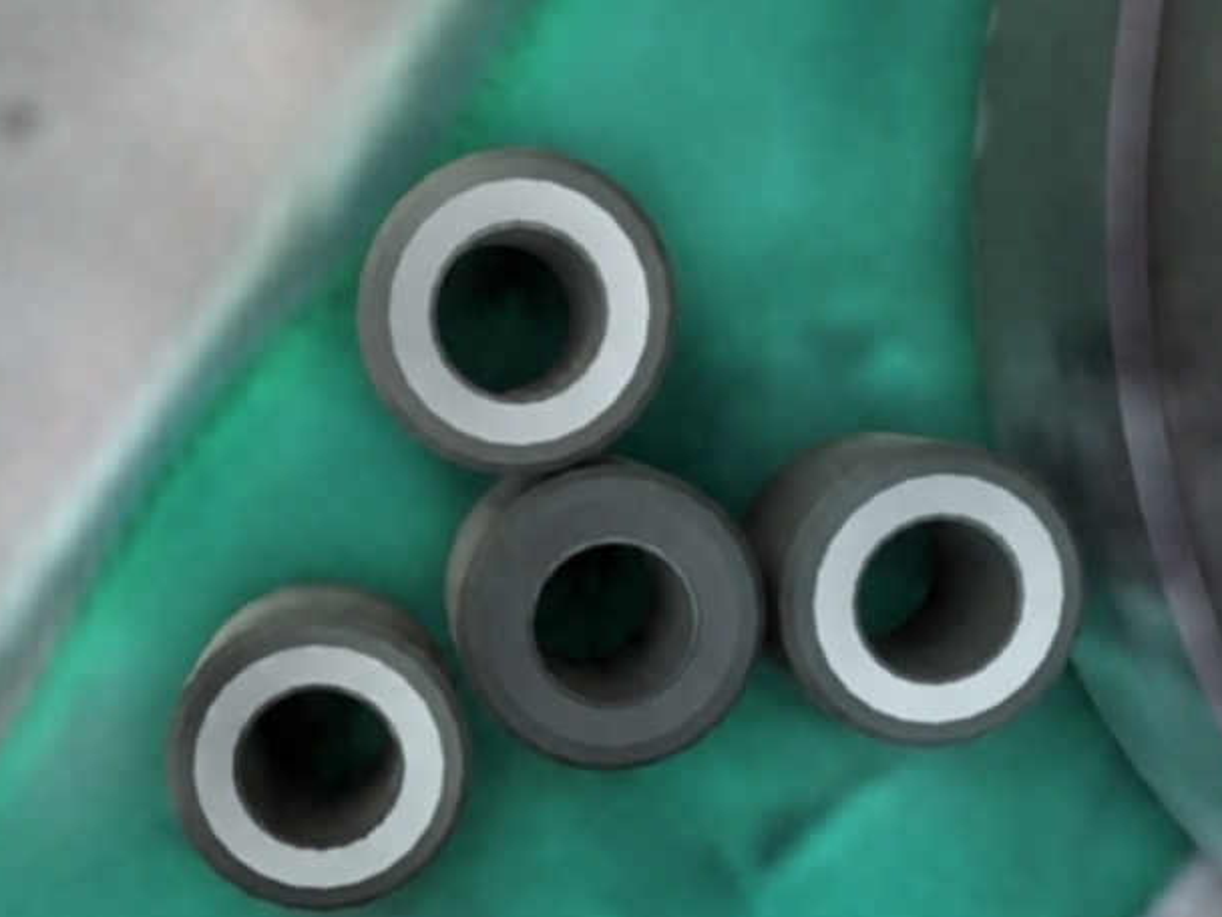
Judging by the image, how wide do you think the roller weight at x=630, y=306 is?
1.9 cm
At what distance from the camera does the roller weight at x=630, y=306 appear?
9.5 cm
